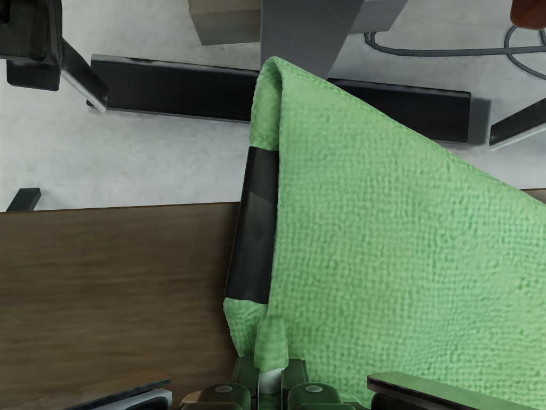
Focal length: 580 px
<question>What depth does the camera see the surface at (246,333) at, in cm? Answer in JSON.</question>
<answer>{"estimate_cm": 17.9}</answer>
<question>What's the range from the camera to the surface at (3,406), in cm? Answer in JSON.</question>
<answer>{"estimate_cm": 18.5}</answer>
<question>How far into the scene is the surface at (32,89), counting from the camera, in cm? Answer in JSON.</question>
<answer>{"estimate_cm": 90.3}</answer>
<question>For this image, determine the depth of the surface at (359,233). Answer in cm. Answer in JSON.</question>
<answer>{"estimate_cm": 17.6}</answer>
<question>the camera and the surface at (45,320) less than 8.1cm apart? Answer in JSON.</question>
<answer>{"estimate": false}</answer>
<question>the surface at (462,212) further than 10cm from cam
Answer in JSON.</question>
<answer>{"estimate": true}</answer>
